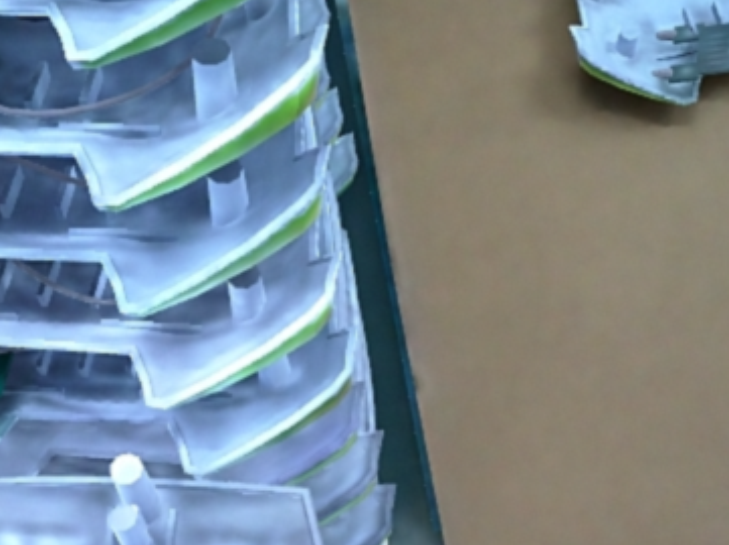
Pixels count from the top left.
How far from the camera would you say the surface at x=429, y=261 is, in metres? 0.387
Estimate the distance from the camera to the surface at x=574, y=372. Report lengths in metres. 0.372
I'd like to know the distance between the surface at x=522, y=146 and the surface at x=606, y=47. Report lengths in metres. 0.038
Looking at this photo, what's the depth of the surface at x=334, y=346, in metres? 0.238
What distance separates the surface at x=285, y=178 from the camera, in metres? 0.205
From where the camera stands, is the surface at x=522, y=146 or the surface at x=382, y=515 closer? surface at x=382, y=515
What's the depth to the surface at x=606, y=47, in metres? 0.389
